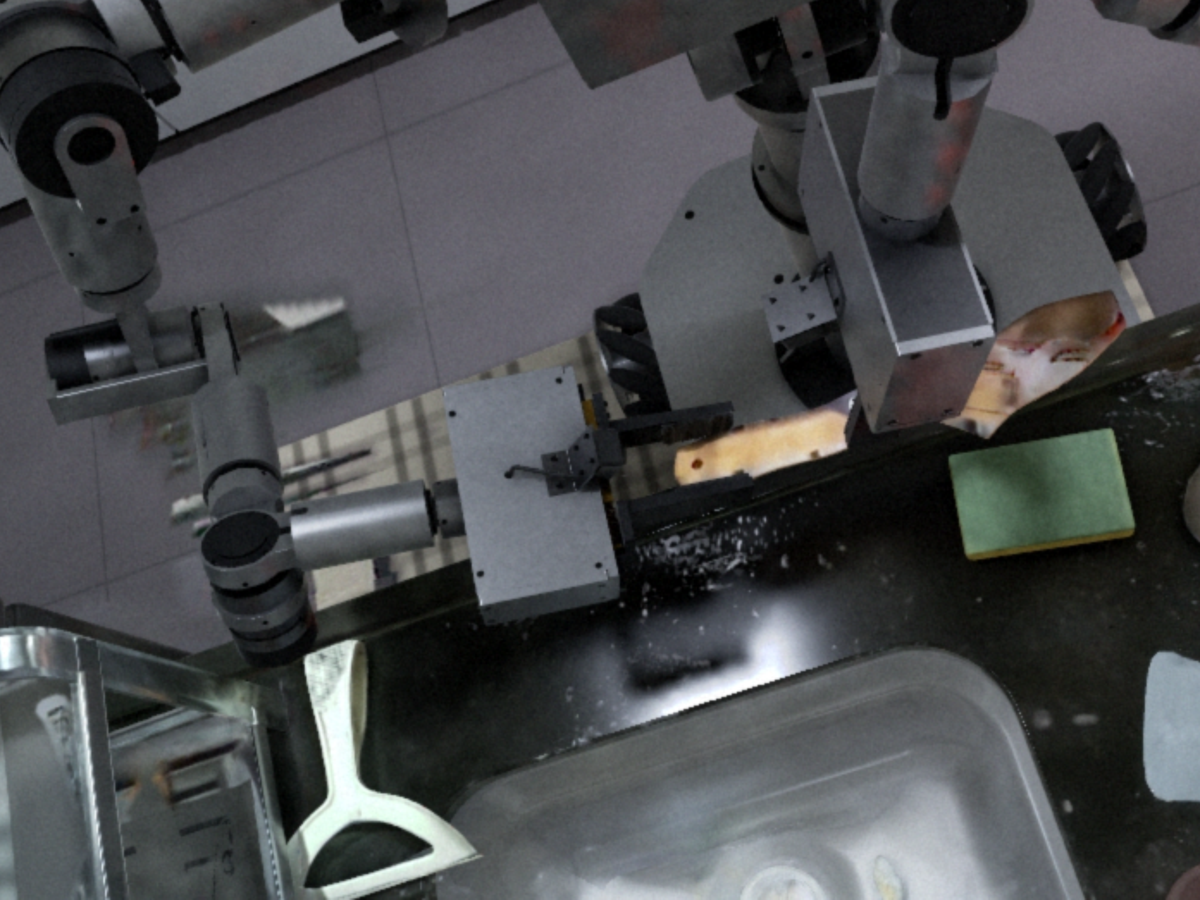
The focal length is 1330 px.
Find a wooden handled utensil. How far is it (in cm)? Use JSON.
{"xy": [1064, 331], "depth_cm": 77.0}
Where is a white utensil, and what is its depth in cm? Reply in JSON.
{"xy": [350, 671], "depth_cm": 98.5}
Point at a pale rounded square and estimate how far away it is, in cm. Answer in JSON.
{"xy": [1195, 708], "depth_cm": 83.9}
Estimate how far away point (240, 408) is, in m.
0.921
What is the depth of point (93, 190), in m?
0.715
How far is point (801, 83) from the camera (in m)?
0.980
